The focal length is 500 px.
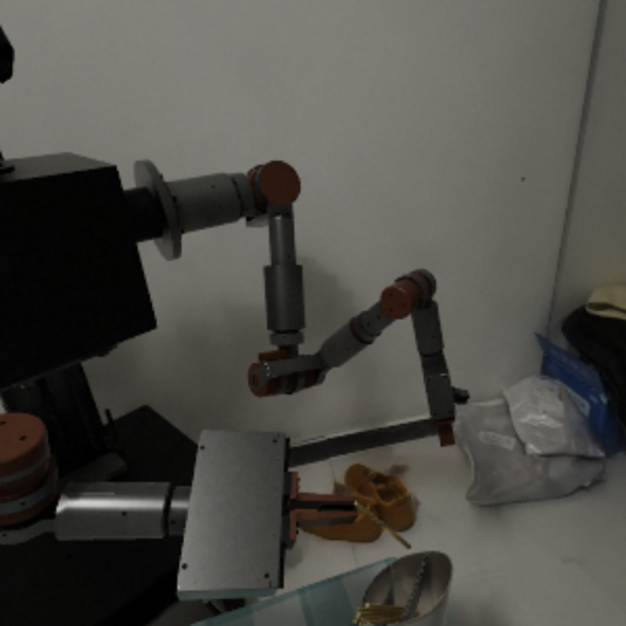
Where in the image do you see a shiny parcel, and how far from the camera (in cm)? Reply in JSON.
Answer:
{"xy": [560, 412], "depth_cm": 146.0}

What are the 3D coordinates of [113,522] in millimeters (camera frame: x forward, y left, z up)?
(452, 166, -182)

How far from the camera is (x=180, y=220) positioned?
91.5cm

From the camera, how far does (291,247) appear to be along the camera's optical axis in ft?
3.128

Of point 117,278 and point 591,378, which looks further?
point 591,378

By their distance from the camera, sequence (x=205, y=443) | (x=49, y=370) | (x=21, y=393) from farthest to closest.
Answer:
(x=21, y=393)
(x=49, y=370)
(x=205, y=443)

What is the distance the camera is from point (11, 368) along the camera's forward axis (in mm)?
786

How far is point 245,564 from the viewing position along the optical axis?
0.437 meters

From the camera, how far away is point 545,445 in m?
1.395

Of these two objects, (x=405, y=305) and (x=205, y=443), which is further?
(x=405, y=305)

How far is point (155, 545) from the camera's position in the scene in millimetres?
1021

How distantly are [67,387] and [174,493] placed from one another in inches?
31.02

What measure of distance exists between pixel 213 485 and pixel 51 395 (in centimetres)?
77.3

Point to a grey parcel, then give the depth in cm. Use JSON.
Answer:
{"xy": [503, 466], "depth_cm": 137.7}

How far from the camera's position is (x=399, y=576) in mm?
719

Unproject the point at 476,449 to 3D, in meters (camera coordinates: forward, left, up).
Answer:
(1.434, -0.505, -0.417)

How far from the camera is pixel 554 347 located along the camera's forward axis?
1.499 metres

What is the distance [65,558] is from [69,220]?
66.3 cm

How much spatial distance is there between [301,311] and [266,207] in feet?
0.698
